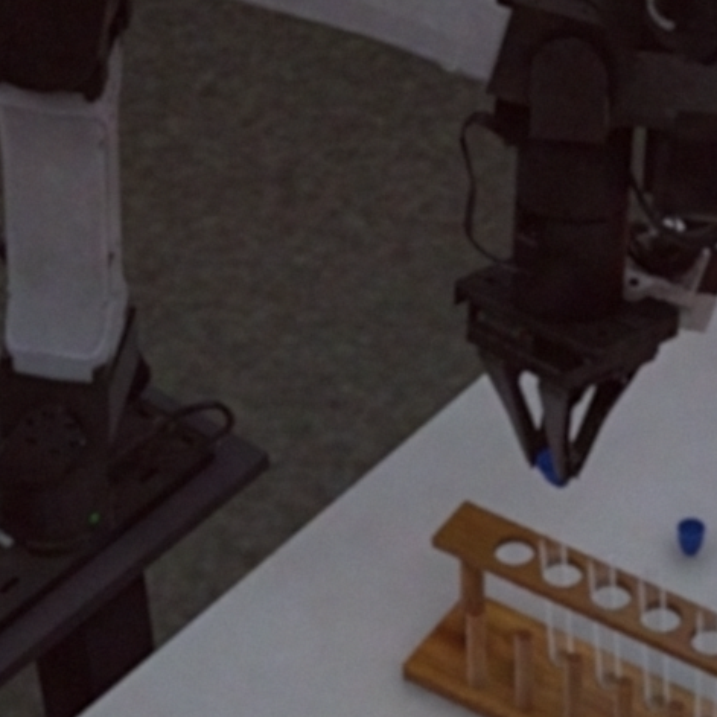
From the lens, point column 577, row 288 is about 4.7 ft away.
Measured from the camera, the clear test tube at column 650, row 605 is 4.9 ft away.
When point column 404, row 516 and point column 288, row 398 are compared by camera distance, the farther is point column 288, row 398.
